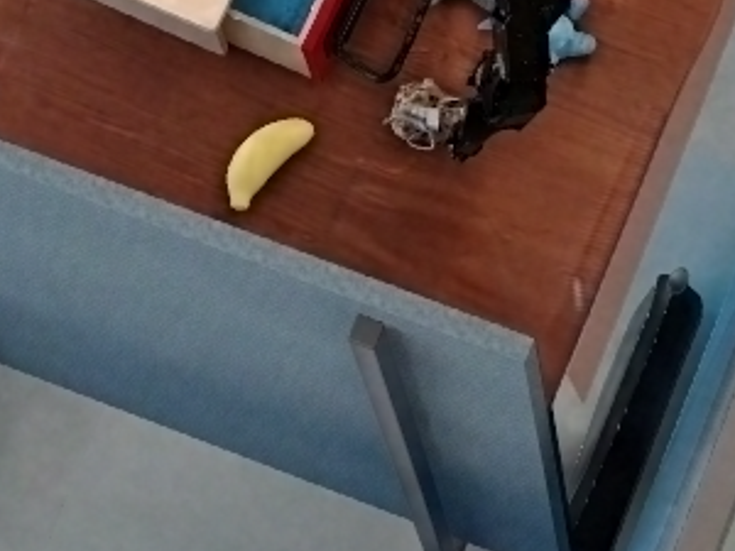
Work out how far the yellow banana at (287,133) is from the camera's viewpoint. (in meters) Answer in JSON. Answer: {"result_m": 3.4}
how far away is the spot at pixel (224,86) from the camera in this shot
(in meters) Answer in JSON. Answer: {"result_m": 3.4}
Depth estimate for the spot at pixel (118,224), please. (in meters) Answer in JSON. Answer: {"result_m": 3.1}
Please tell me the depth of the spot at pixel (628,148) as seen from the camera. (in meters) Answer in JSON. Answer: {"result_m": 3.4}
